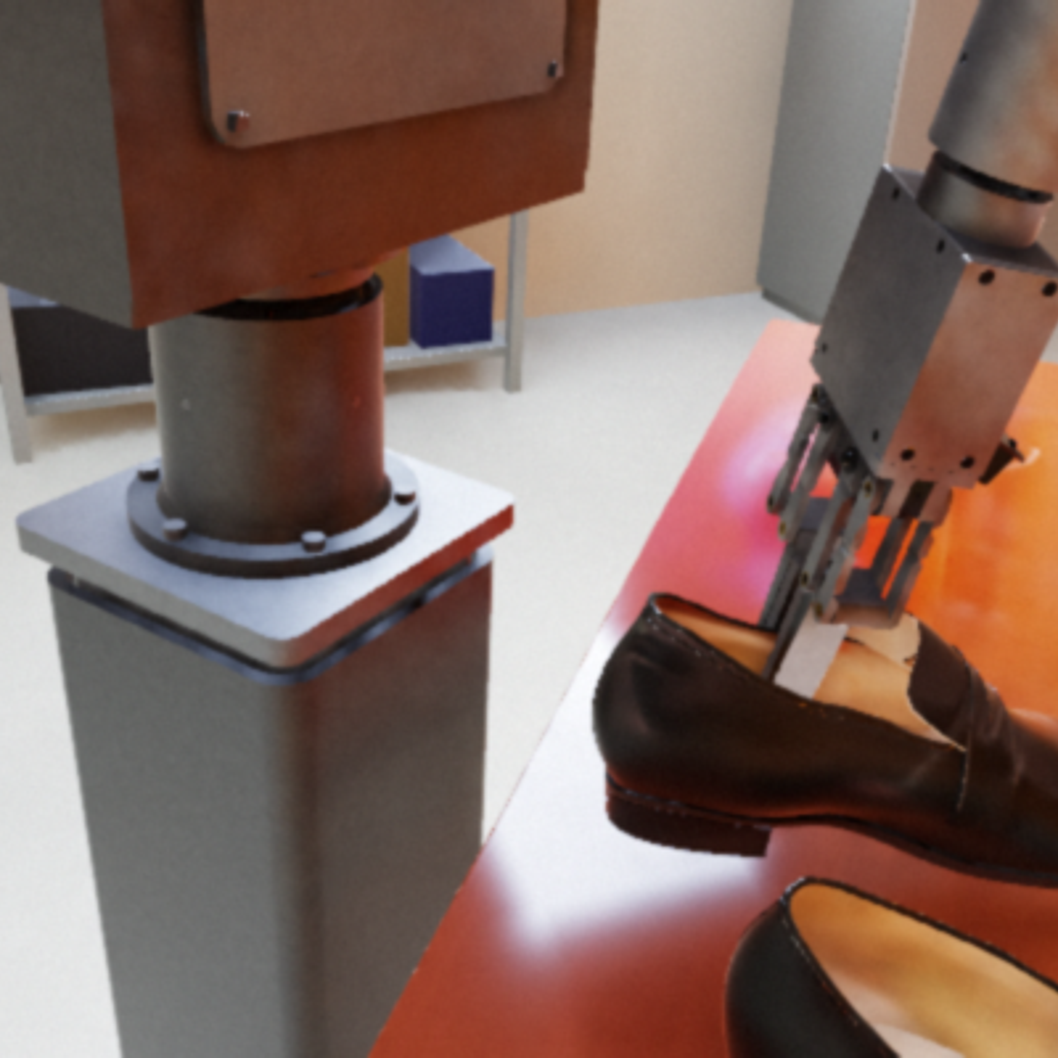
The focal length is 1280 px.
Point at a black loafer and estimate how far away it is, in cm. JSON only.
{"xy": [715, 733], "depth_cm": 47.3}
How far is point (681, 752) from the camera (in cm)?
47.6
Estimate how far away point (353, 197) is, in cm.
48.4
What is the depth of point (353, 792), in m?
0.609
